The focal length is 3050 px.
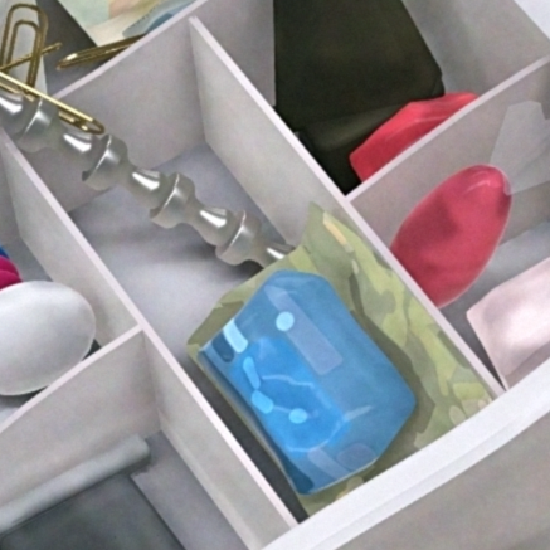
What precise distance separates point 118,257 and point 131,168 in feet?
0.092

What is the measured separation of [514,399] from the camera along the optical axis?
1.771 feet

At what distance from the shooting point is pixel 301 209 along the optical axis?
59.9cm

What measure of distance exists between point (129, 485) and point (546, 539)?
80 mm

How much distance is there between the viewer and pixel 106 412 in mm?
579

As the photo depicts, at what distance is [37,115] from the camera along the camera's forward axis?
1.932ft

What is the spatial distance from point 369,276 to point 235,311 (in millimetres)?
38

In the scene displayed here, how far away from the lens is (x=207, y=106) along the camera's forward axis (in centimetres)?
62.4

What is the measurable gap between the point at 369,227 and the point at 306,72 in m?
0.045

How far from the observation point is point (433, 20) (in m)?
0.626

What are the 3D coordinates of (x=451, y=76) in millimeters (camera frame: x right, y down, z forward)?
(37, -41, 632)

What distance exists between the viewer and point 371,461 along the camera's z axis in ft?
1.847

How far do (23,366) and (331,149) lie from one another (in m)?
0.075

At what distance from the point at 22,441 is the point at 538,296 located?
0.100 metres

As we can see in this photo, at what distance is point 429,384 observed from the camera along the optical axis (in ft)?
1.843

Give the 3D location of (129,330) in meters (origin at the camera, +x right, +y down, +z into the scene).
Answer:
(-0.028, 0.010, 0.578)

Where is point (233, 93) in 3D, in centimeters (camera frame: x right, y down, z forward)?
(-0.8, -3.6, 60.3)

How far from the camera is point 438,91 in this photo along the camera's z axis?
1.996ft
